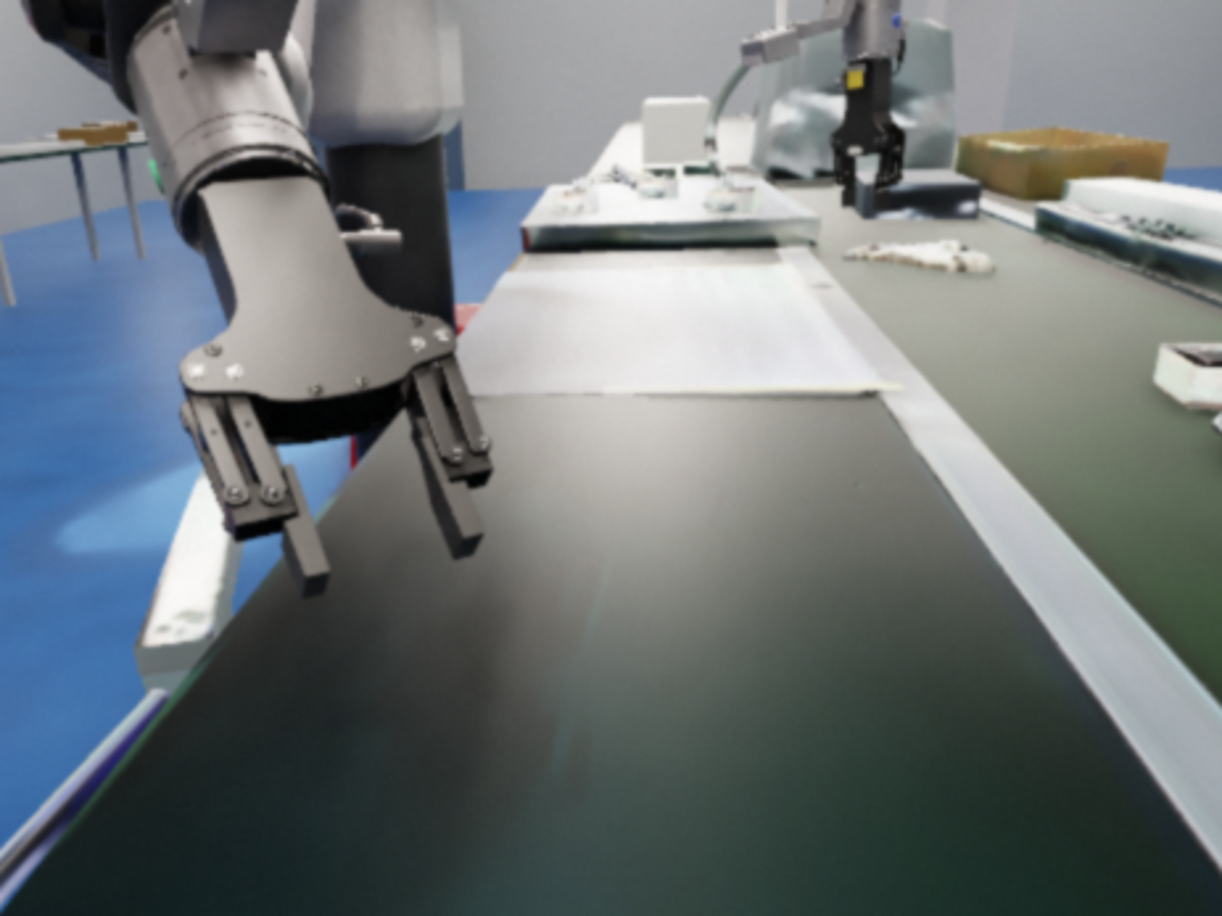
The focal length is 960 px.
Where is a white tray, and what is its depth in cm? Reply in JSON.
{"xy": [552, 236], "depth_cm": 118.0}
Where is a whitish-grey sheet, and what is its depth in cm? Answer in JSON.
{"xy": [761, 326], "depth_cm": 80.5}
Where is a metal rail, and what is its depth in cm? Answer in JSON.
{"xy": [1157, 698], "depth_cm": 31.3}
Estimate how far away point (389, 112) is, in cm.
93.2
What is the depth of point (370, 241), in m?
0.353
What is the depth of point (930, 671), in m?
0.335
